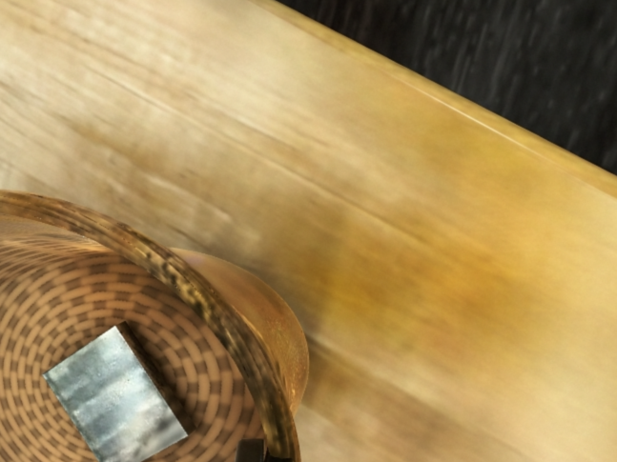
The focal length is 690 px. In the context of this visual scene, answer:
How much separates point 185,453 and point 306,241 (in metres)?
0.095

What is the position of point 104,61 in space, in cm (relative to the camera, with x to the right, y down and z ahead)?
(-7.8, -6.5, 26.4)

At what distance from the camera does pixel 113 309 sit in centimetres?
26.6

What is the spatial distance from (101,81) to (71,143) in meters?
0.028

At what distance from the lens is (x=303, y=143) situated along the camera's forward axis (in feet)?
0.814

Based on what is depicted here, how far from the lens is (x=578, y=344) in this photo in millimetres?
234

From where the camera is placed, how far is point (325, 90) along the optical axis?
24.3cm

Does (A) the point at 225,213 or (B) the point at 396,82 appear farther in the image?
(A) the point at 225,213

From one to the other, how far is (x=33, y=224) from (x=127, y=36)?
0.095m

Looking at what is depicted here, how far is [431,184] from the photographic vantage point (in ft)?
0.782

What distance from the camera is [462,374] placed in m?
0.246

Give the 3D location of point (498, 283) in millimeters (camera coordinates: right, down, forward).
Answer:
(65, 18, 238)

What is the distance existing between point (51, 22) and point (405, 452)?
0.213 meters

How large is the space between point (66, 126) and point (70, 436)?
0.417 ft

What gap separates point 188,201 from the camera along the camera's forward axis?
0.264 meters

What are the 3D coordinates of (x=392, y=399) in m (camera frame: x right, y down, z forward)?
(0.031, 0.062, 0.254)

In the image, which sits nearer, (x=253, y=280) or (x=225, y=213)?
(x=253, y=280)

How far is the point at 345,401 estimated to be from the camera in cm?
25.9

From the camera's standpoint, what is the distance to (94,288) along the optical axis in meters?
0.268

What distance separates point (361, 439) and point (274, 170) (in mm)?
107
